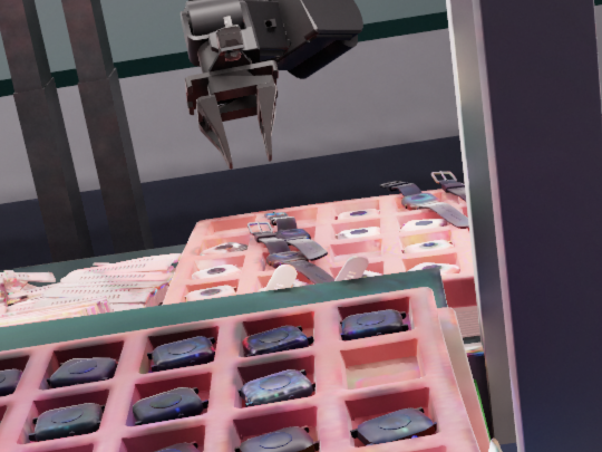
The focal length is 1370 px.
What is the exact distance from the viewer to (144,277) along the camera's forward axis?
56.93 inches

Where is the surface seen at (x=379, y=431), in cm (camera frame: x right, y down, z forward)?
(4.7, 12.2, 81.0)

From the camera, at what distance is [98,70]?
194.7cm

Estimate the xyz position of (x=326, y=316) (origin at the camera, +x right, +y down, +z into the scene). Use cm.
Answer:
(1.8, 6.6, 99.5)

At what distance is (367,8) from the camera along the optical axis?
2999 mm

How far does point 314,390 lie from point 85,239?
1221mm

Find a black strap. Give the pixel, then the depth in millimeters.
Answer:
[288, 222], 1474 millimeters

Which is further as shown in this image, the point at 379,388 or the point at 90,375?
the point at 90,375

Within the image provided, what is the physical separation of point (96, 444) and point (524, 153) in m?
0.35

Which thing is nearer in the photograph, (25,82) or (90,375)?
(90,375)

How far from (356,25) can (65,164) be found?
497mm

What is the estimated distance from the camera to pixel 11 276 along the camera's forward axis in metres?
1.52

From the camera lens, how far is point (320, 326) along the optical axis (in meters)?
0.98

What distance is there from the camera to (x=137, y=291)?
4.593 ft

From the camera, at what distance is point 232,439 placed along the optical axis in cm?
83.3

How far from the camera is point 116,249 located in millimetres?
2030

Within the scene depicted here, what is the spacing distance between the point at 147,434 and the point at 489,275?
0.41m

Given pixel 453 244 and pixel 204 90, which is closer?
pixel 453 244
